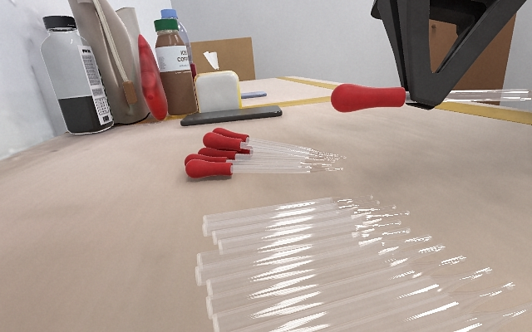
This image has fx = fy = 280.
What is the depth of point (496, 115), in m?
0.324
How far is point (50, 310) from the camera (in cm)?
10.9
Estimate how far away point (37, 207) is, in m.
0.204
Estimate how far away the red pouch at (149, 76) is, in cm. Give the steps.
Actual span ≈ 16.3 cm
Edge pixels: (139, 34), (160, 120)
Apparent span = √((160 - 139)² + (120 - 34)²) = 89 px
Depth = focal length · actual span / apparent span = 280 · 16.3 / 89 = 51.3 cm
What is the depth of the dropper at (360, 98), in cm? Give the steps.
Actual span ≈ 4.1 cm
Edge pixels: (330, 98), (410, 98)
Apparent span = 410 - 330 = 80 px
Depth = focal length · actual span / apparent span = 280 · 4.1 / 80 = 14.3 cm
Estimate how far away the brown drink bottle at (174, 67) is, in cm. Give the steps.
Actual span ≈ 15.4 cm
Edge pixels: (167, 30), (183, 115)
Apparent span = √((183 - 167)² + (115 - 30)²) = 86 px
Depth = focal length · actual span / apparent span = 280 · 15.4 / 86 = 50.1 cm
